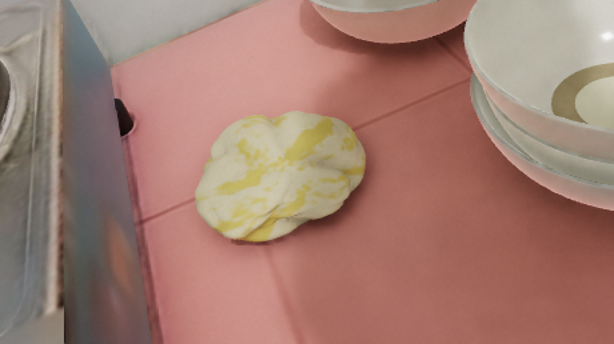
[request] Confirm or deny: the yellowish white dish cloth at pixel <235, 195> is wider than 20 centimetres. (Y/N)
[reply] N
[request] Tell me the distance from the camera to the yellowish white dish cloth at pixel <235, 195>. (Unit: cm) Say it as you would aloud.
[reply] Thirty-one centimetres
